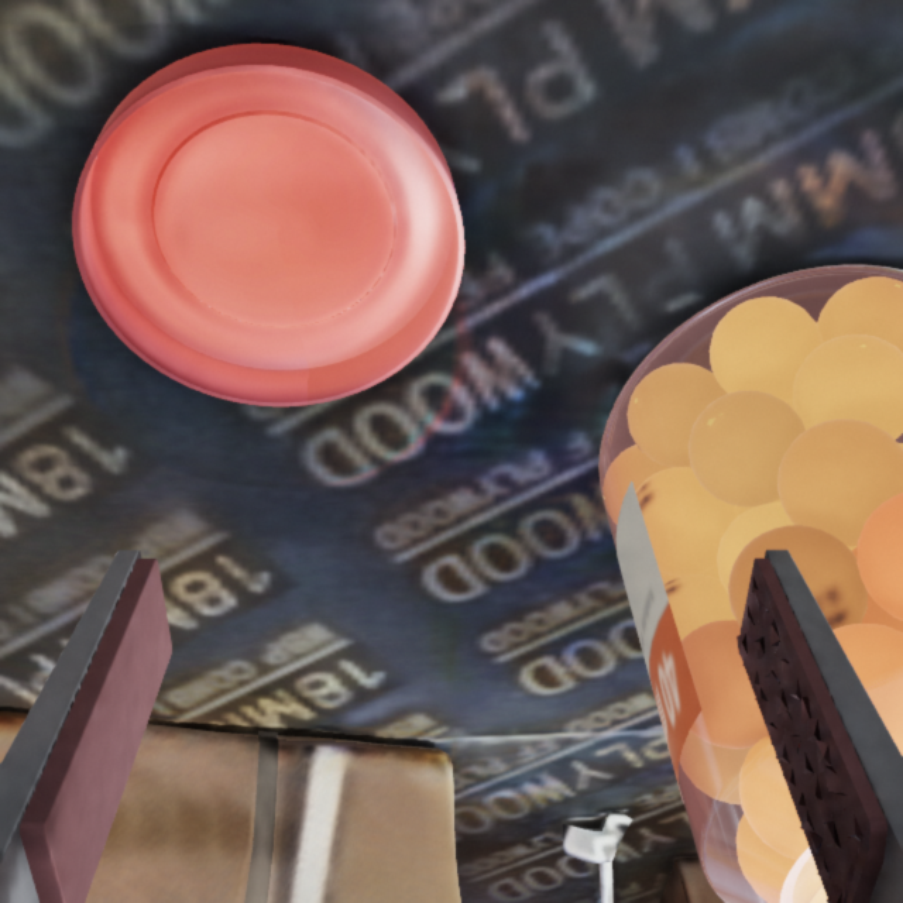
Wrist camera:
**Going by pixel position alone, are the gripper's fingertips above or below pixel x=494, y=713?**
In the picture, the gripper's fingertips are above pixel x=494, y=713.

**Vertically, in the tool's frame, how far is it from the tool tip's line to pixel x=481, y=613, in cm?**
Shift 21.1 centimetres down to line up.

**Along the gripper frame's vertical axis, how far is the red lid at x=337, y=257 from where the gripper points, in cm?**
It's 1.7 centimetres down.

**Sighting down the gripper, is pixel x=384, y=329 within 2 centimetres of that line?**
No.

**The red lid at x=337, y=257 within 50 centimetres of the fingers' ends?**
Yes.

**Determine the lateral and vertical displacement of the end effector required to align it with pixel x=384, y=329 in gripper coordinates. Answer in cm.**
Shift 2.5 centimetres to the left and 4.8 centimetres down.

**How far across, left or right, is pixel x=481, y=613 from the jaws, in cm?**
Something like 1.4 centimetres to the right.

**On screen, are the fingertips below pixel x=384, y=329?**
Yes.

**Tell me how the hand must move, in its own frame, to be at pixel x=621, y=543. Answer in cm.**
In the gripper's frame, the offset from the fingertips to pixel x=621, y=543 is 6.3 centimetres to the right, 11.8 centimetres down and 18.8 centimetres forward.

